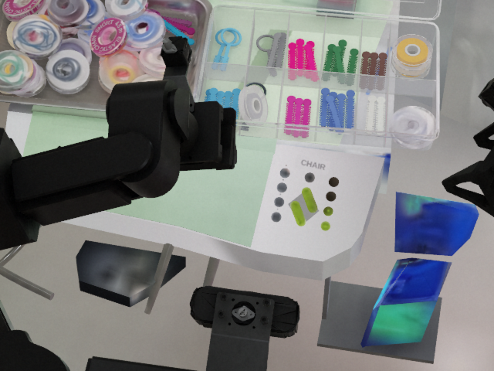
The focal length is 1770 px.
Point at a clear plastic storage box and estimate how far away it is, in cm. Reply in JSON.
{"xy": [239, 73], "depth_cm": 219.5}
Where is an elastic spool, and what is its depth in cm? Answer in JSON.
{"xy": [45, 41], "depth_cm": 219.7}
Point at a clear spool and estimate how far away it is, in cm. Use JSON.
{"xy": [248, 100], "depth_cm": 213.9}
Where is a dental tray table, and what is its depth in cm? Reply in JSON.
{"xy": [323, 211], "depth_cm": 213.2}
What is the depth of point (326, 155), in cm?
215.2
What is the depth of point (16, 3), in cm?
224.3
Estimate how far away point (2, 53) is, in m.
2.188
